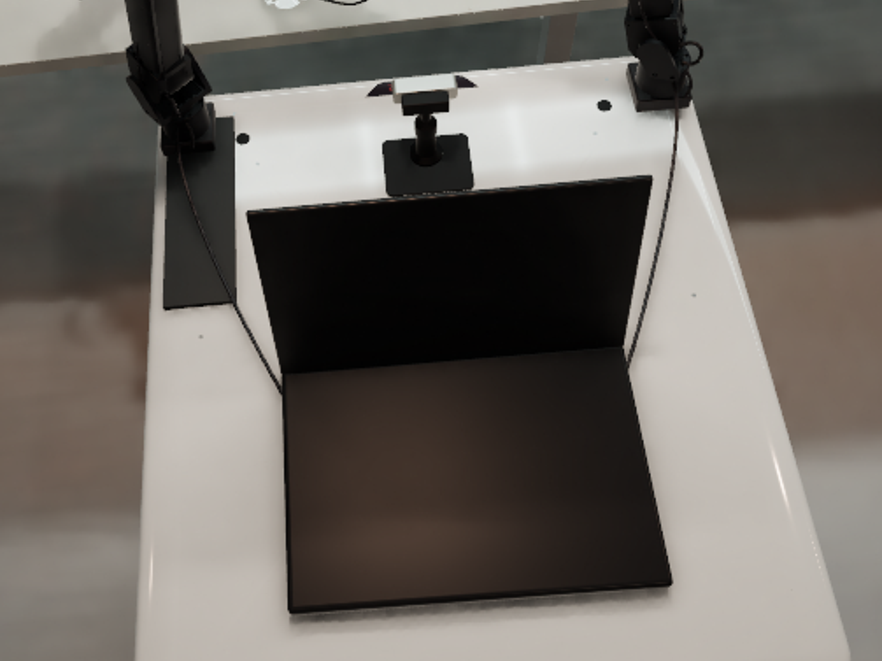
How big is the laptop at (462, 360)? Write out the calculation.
Real span: about 40.4 cm
Opposite edges: (449, 193), (483, 601)
Span in the image = sqrt((483 - 449)^2 + (601 - 193)^2) = 409 px
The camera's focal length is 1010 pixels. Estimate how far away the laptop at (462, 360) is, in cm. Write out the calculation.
Depth = focal length * real span / span in the image = 1010 * 40.4 / 409 = 99.8 cm
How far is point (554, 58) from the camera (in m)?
1.91
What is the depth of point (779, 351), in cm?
191.1
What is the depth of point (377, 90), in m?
1.34
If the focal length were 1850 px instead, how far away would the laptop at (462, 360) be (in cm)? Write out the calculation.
Depth = focal length * real span / span in the image = 1850 * 40.4 / 409 = 182.7 cm
